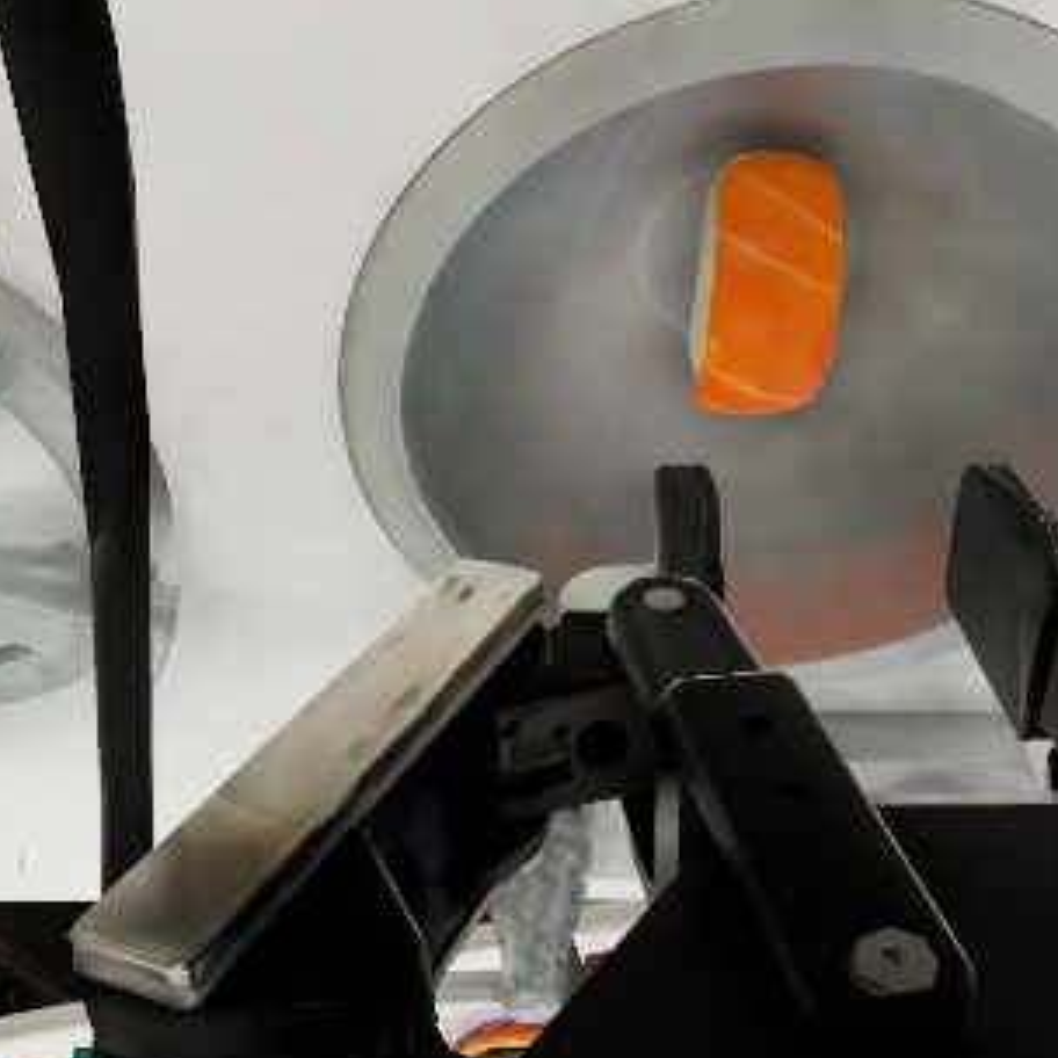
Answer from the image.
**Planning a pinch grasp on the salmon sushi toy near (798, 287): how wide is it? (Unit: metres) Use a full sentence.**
To grasp the salmon sushi toy near (798, 287), the gripper must open about 0.031 metres.

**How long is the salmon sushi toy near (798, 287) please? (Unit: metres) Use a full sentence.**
Along its longest axis, the salmon sushi toy near (798, 287) measures 0.055 metres.

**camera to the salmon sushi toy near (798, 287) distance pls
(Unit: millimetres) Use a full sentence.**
The distance between the lens and the salmon sushi toy near (798, 287) is 242 millimetres.

